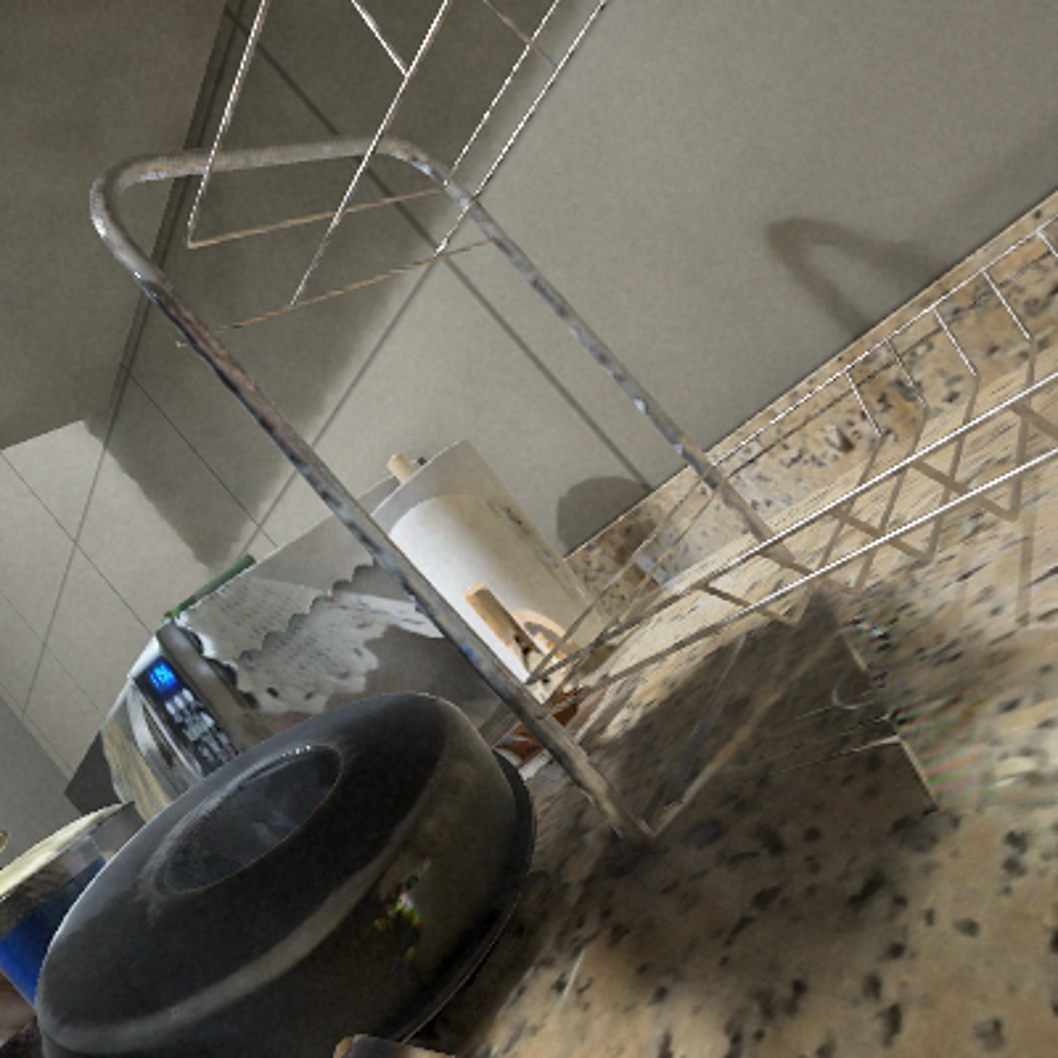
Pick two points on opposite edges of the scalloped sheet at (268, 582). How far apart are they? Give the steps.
True size: about 5.8 cm
Edges: (254, 563), (293, 614)
Size in the image = sqrt((293 - 254)^2 + (614 - 563)^2) = 64 px
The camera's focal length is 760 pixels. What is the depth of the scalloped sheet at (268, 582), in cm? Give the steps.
Depth = focal length * true size / size in the image = 760 * 5.8 / 64 = 68.9 cm
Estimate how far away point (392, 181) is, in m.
0.753
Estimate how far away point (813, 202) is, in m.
0.556
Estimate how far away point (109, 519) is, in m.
1.447
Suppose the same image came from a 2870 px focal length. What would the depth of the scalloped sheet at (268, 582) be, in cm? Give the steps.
Depth = focal length * true size / size in the image = 2870 * 5.8 / 64 = 260.1 cm
